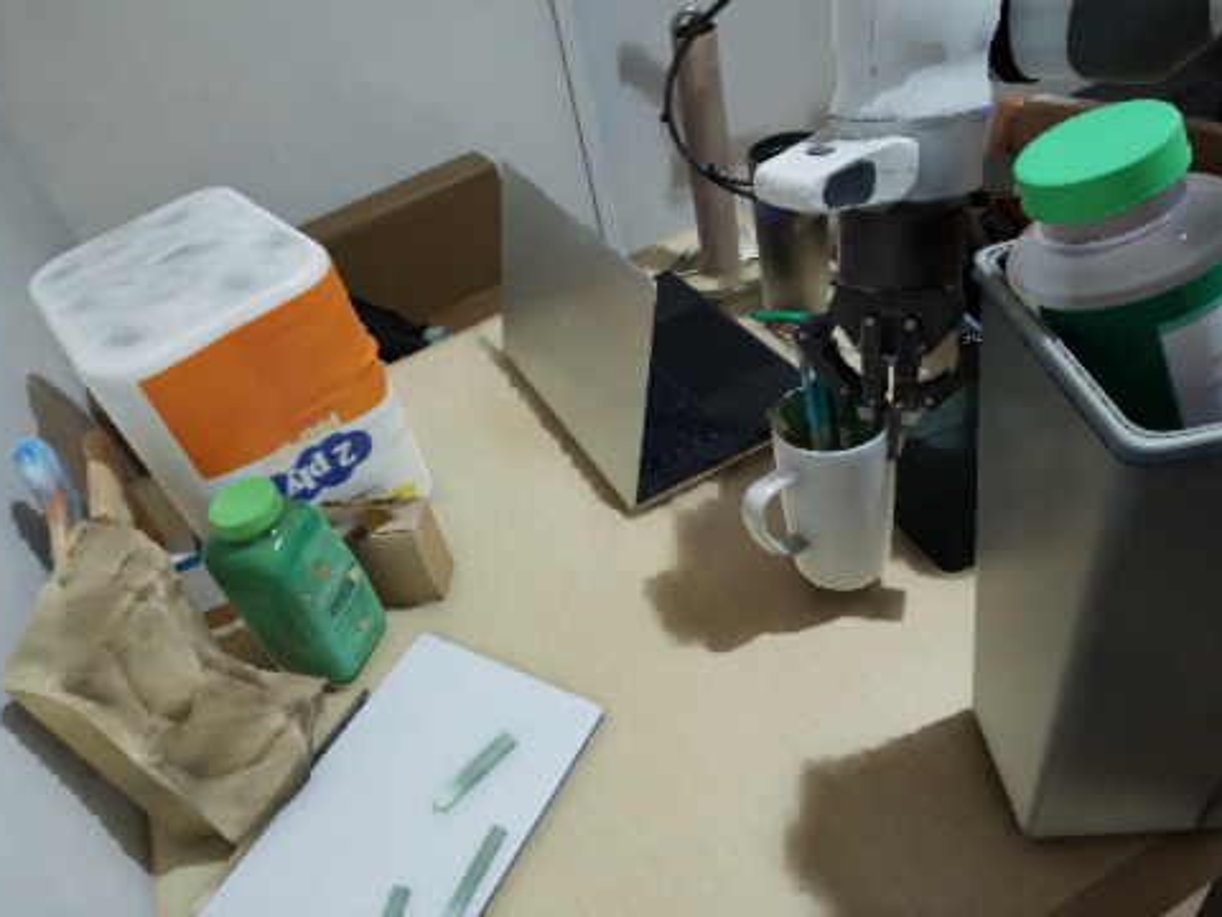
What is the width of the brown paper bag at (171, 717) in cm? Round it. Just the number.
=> 14
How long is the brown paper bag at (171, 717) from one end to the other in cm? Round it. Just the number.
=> 25
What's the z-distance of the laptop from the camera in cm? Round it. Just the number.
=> 98
